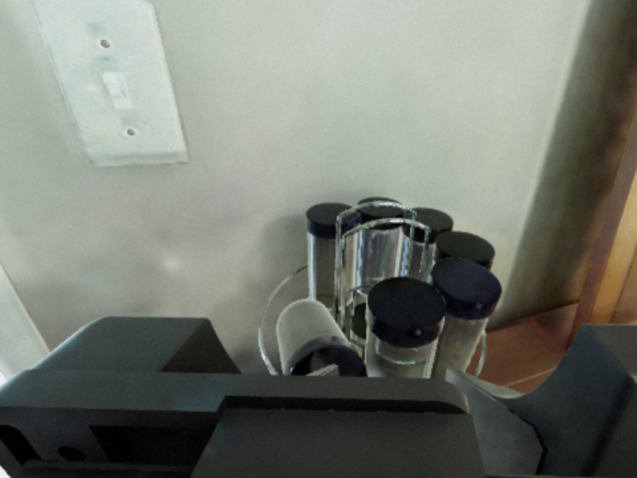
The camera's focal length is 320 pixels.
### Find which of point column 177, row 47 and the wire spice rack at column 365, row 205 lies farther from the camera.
point column 177, row 47

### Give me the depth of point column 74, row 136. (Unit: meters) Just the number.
0.280

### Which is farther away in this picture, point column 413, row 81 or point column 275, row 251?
point column 275, row 251

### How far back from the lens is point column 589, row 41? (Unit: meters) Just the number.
0.288

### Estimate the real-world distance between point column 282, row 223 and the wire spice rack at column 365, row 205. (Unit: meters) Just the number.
0.138

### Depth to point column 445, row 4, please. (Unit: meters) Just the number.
0.258

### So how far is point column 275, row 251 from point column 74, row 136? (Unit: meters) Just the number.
0.181

